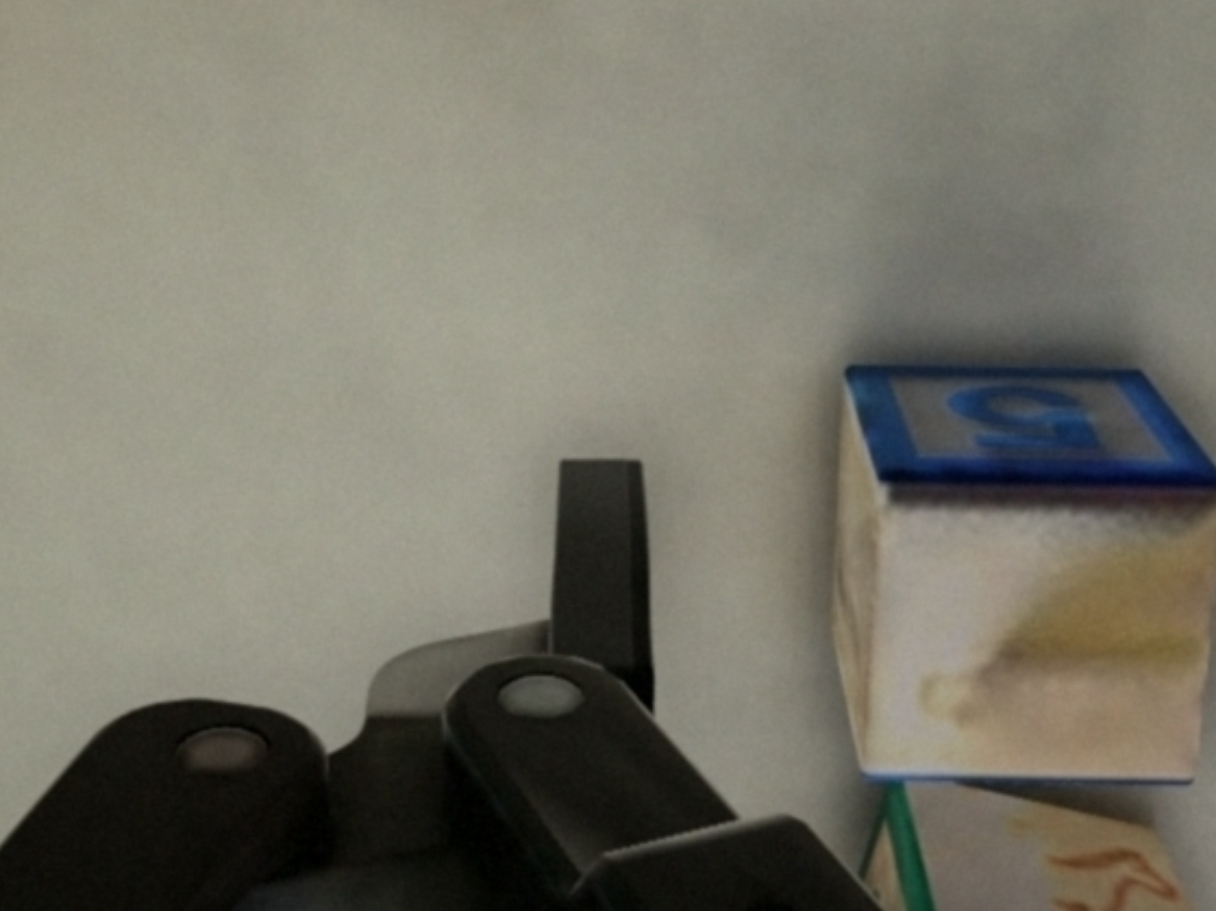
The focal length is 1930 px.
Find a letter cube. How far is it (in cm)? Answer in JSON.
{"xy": [953, 649], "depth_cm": 16.1}
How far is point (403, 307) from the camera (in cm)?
18.3
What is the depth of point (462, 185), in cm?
17.9
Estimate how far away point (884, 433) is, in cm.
16.5
